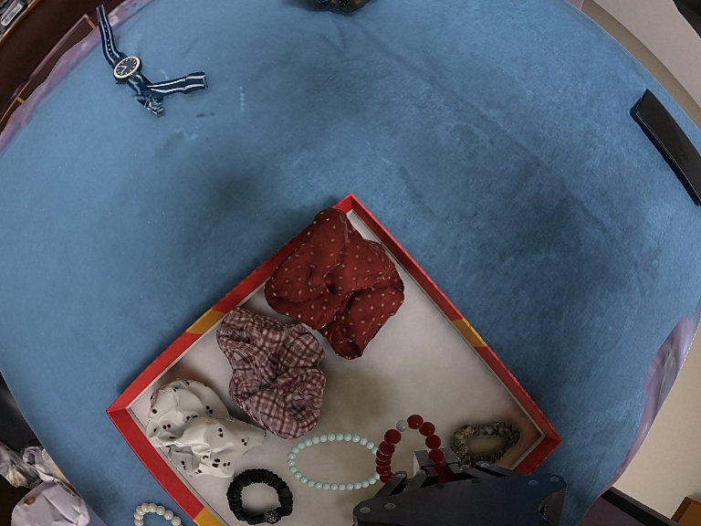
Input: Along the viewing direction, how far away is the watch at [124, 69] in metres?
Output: About 0.289 m from the camera.
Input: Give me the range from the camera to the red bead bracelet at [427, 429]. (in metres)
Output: 0.157 m from the camera.
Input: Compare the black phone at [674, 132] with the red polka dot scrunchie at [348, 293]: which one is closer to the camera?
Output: The red polka dot scrunchie is closer to the camera.
